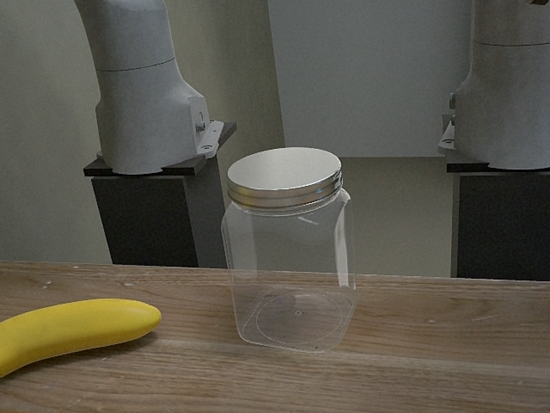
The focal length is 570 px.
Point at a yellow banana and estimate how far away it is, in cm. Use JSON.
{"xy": [86, 328], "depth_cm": 43.3}
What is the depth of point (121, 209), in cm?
82.4
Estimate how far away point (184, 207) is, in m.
0.799
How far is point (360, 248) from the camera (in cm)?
229.8
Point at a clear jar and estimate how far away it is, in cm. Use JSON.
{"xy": [312, 270], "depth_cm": 38.9}
